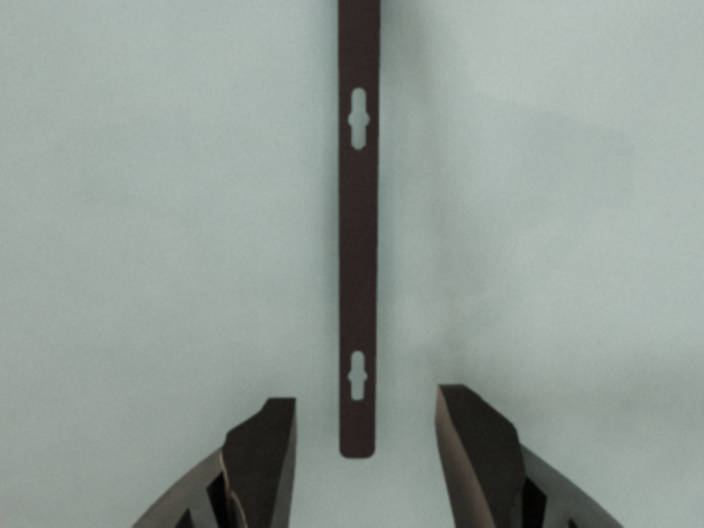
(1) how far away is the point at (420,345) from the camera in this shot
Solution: 15.6 cm.
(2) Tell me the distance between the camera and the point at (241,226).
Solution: 14.6 cm.
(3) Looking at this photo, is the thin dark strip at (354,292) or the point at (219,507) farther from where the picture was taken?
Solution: The thin dark strip at (354,292).
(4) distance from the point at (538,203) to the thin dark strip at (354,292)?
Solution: 3.0 cm.
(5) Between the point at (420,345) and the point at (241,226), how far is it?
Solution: 3.5 cm.
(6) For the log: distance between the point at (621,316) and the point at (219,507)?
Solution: 7.1 cm.
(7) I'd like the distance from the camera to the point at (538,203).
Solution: 14.6 cm.
